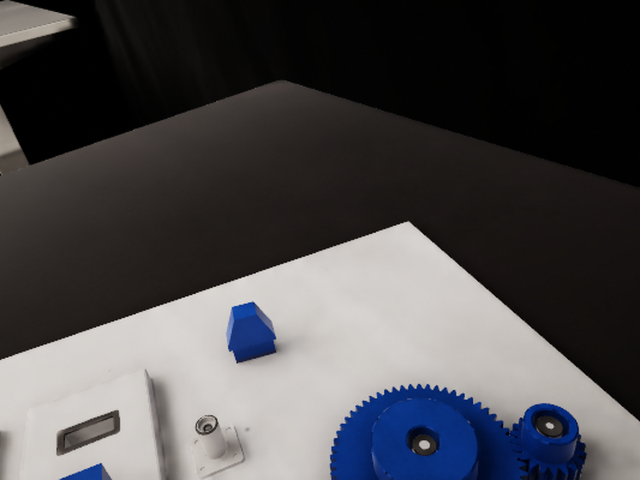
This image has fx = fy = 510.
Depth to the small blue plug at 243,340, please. 0.220 m.
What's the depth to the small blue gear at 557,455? 0.160 m.
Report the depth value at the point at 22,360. 0.247 m.
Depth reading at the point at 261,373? 0.221 m.
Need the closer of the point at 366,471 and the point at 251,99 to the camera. The point at 366,471.
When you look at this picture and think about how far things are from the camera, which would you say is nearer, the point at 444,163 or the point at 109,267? The point at 109,267.
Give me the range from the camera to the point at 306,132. 0.461 m.
